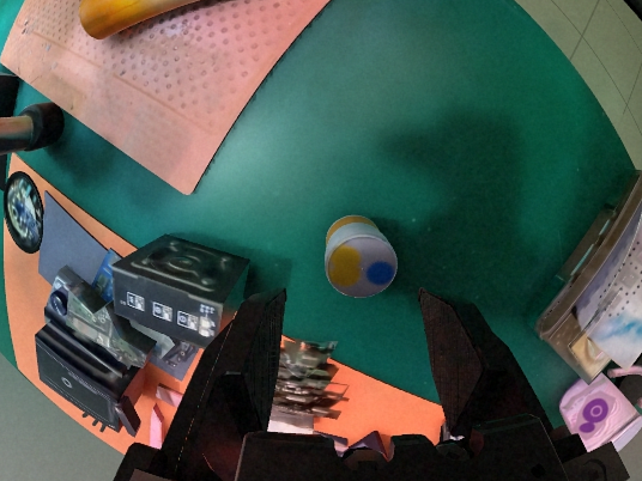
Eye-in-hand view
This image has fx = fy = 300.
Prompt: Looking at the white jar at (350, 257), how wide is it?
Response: It's about 3.2 cm across.

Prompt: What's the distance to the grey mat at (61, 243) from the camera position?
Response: Estimated at 16.6 cm.

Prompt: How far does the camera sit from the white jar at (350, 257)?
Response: The depth is 13.1 cm.

